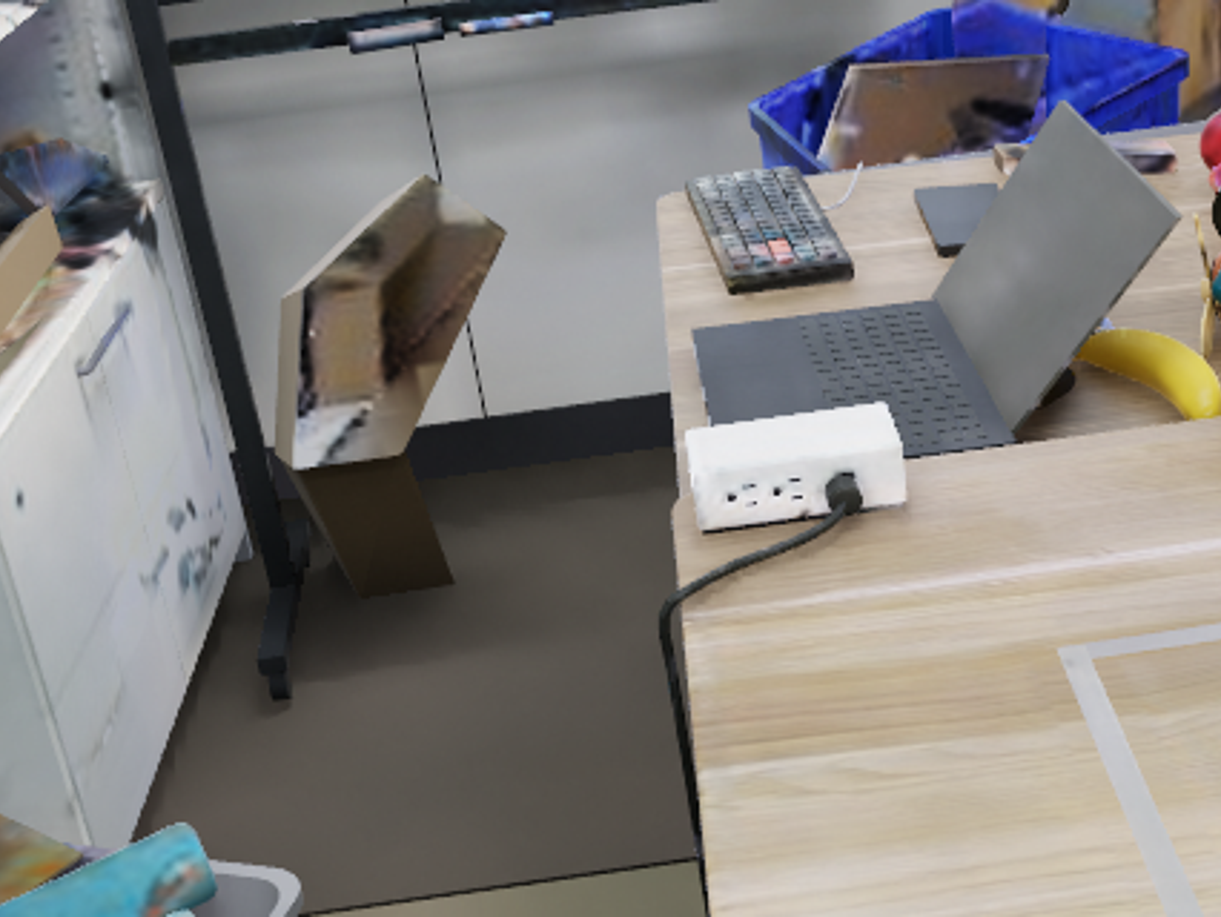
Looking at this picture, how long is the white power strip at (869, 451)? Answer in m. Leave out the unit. 0.14
